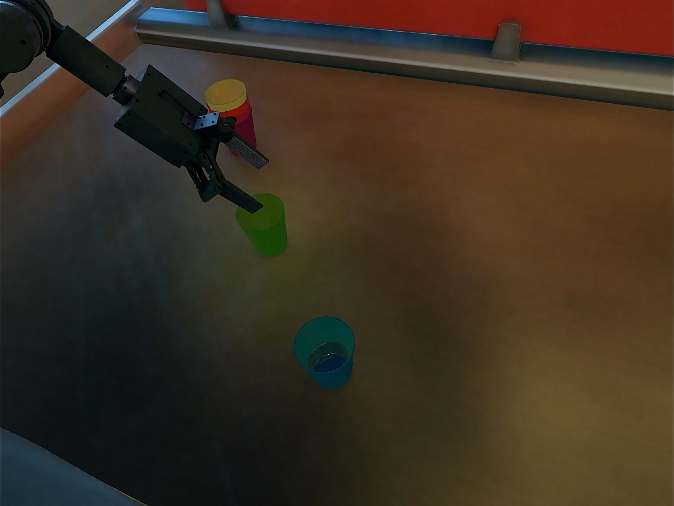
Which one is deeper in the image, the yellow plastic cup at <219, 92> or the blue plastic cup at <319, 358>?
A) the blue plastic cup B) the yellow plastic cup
B
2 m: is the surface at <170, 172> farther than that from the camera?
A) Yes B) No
B
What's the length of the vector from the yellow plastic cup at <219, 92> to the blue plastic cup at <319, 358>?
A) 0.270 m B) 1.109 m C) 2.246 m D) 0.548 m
D
